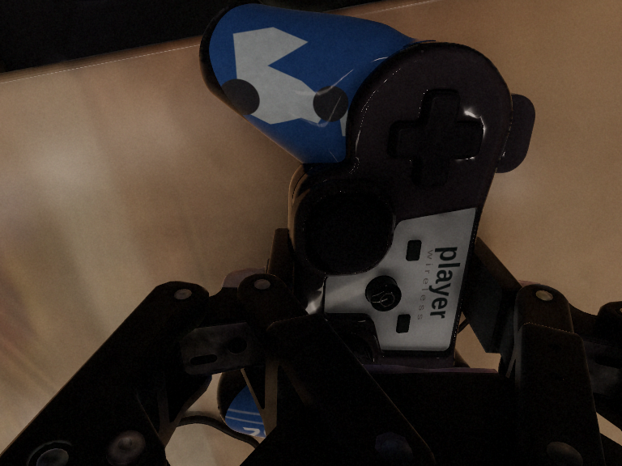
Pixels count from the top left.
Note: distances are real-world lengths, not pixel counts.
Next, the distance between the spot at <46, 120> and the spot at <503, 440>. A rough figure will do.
18 centimeters
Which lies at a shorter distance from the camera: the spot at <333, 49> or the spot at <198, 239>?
The spot at <333, 49>
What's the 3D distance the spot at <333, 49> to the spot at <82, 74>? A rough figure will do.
10 centimeters
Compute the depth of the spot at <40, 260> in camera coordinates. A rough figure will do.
20 centimeters
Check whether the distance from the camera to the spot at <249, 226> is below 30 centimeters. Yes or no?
Yes
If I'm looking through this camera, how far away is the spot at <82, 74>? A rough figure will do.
17 centimeters
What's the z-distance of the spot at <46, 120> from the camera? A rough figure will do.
17 centimeters
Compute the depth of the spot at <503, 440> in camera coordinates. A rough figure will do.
8 centimeters
